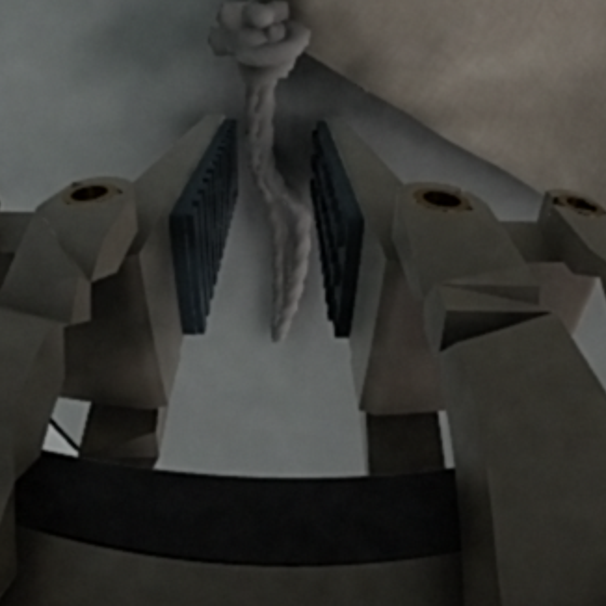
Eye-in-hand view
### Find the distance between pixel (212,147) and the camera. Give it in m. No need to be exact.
0.07m

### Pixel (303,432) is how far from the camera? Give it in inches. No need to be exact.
6in

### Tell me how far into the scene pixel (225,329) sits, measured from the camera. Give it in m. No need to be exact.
0.13m

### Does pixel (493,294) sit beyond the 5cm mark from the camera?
No

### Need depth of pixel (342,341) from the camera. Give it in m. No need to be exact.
0.13m

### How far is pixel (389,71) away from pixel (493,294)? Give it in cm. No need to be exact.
6cm

